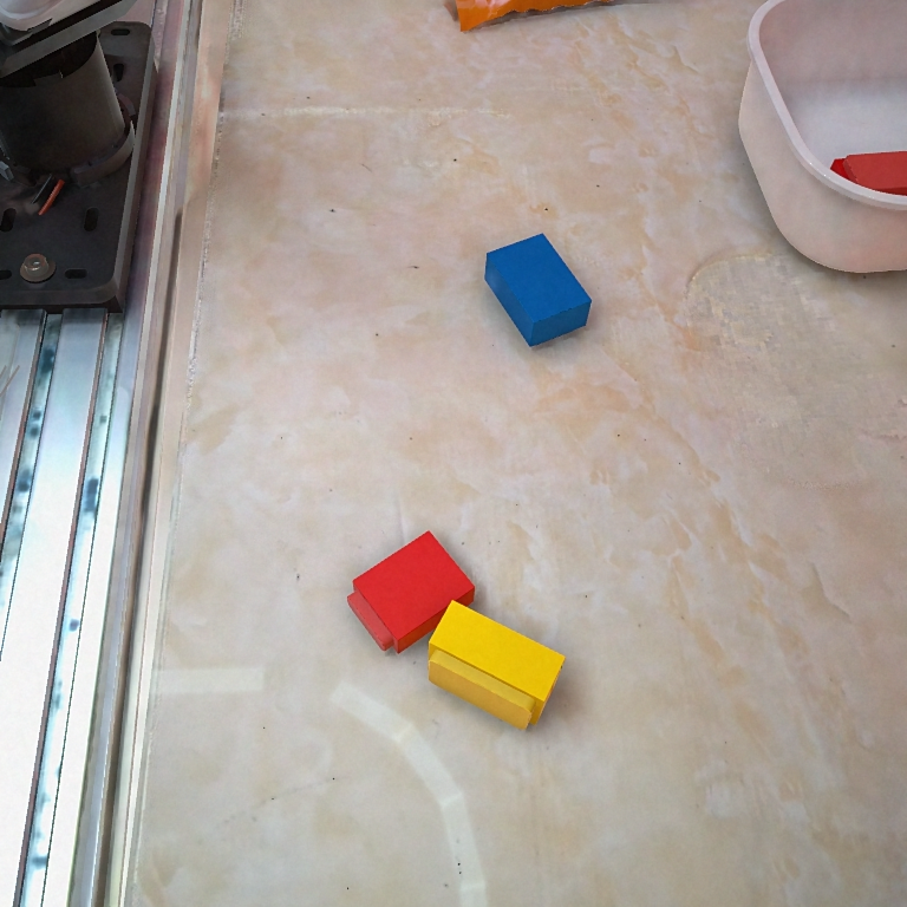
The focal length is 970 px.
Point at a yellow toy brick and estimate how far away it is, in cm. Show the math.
Pixel: (484, 653)
Opposite edges: (431, 637), (549, 696)
Span in pixels = √((549 − 431)² + (696 − 637)²) = 132 px
Real span ≈ 4.8 cm
Distance = focal length × real span ÷ span in pixels = 970 × 4.8 ÷ 132 = 35.3 cm
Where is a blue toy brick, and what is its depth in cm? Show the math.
Pixel: (545, 297)
Opposite edges: (508, 245), (566, 332)
Span in pixels = √((566 − 508)² + (332 − 245)²) = 105 px
Real span ≈ 5.2 cm
Distance = focal length × real span ÷ span in pixels = 970 × 5.2 ÷ 105 = 48.0 cm
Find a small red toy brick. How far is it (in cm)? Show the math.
Pixel: (419, 578)
Opposite edges: (363, 625), (454, 561)
Span in pixels = √((454 − 363)² + (625 − 561)²) = 111 px
Real span ≈ 4.5 cm
Distance = focal length × real span ÷ span in pixels = 970 × 4.5 ÷ 111 = 39.3 cm
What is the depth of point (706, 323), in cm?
48.9
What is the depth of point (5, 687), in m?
0.382
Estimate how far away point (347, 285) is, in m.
0.493
